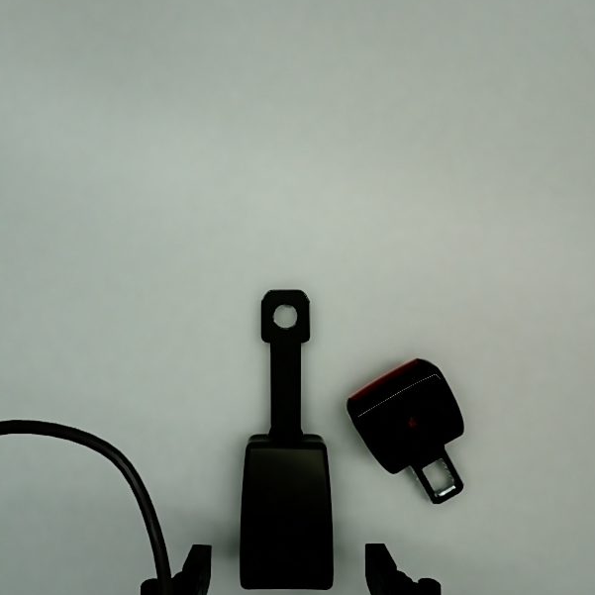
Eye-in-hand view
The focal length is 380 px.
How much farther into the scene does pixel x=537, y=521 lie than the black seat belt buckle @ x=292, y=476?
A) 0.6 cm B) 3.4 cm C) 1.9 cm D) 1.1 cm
B
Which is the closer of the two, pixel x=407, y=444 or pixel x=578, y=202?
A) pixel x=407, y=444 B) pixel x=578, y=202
A
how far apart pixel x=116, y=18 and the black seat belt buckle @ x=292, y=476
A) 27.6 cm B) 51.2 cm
A
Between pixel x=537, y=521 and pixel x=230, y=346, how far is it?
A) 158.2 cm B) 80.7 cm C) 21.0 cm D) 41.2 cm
C
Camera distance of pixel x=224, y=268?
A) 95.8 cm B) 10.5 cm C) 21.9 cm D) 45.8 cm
C
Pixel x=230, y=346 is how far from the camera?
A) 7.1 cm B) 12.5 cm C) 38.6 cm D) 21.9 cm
D
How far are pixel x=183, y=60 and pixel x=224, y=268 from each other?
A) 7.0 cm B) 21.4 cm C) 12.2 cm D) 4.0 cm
C
